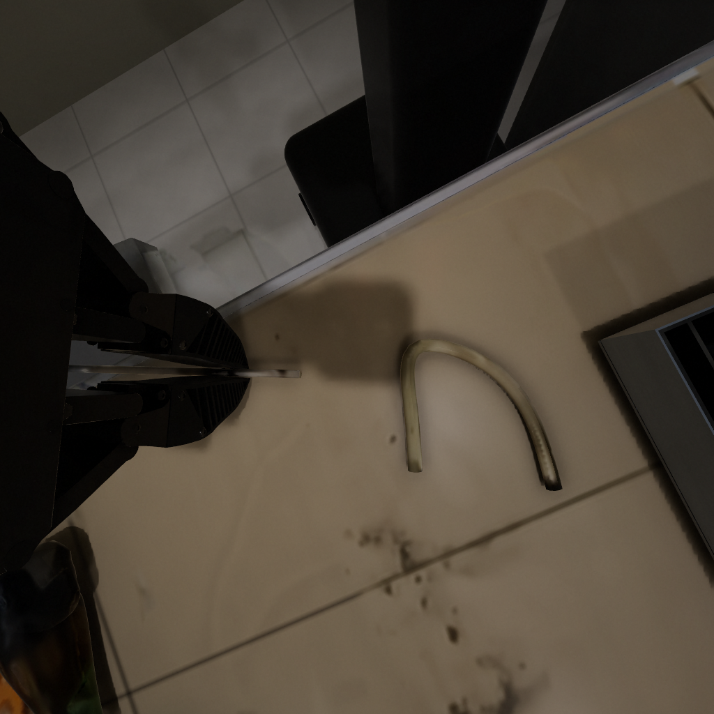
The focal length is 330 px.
The distance from the camera to the beige tube at (551, 467) comes out to 6 in.
The distance from the camera to the long thin metal rod at (130, 370) comes out to 7 in.
The distance from the camera to the point at (125, 347) comes out to 4 in.
